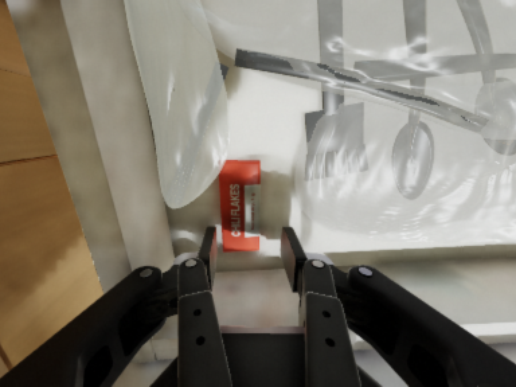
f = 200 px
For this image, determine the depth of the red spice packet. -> 0.146m, roughly.
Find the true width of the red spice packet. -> Best guess: 0.027m.
